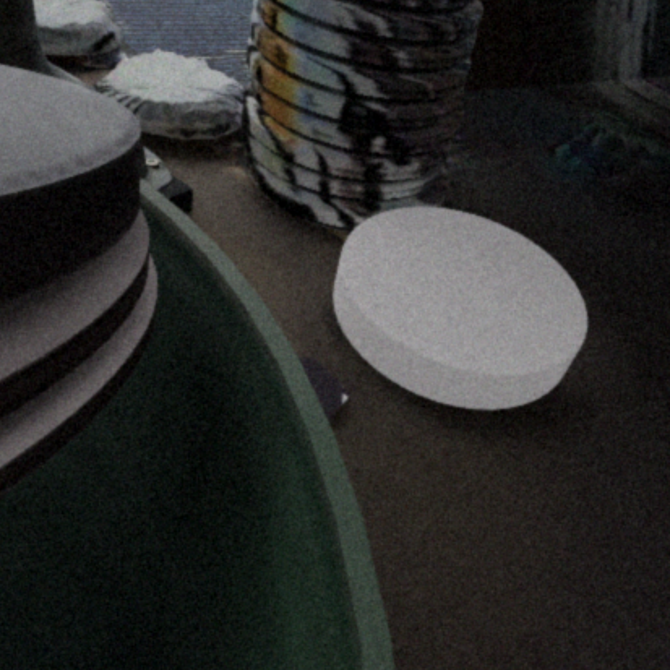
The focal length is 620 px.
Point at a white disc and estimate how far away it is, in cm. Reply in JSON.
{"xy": [409, 276], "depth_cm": 51.6}
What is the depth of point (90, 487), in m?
0.293
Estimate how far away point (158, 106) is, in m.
0.648
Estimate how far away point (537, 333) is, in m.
0.494
